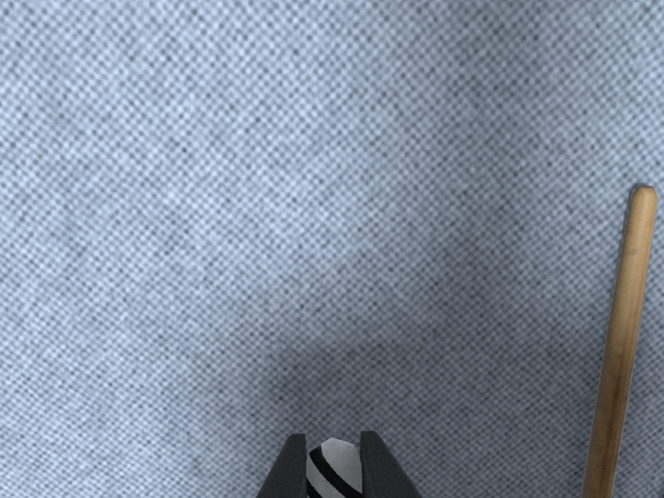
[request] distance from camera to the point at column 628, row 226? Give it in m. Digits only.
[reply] 0.104
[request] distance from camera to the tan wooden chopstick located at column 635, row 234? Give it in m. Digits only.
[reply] 0.103
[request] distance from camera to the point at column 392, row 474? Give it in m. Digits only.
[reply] 0.085
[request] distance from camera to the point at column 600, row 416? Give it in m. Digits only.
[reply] 0.117
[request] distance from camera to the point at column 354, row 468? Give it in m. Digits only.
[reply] 0.101
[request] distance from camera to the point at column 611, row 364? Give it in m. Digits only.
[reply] 0.112
